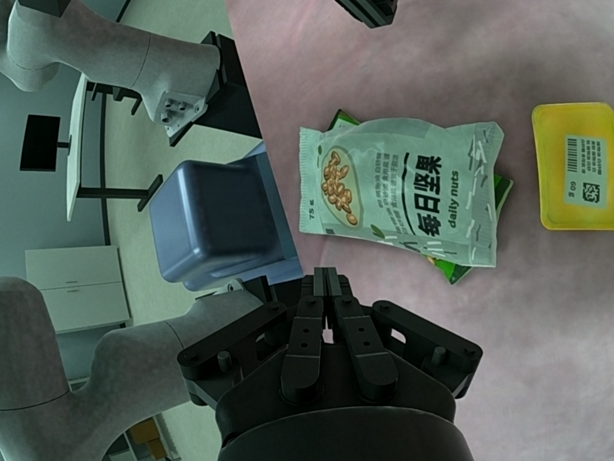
Input: Tell me how far into the scene the snack bag at (394,198) sits, measured from the camera. Answer in a sentence.
Output: Its depth is about 22.1 cm.
Input: Is pixel (133,45) more remote from the camera than pixel (150,98)? Reply YES or NO.
Output: NO
Input: Is the distance from the camera to pixel (239,278) greater than the distance to pixel (33,321)? Reply YES or NO.
Output: YES
Input: Is pixel (123,38) further back in the scene than pixel (234,221)? Reply YES or NO.
Output: NO
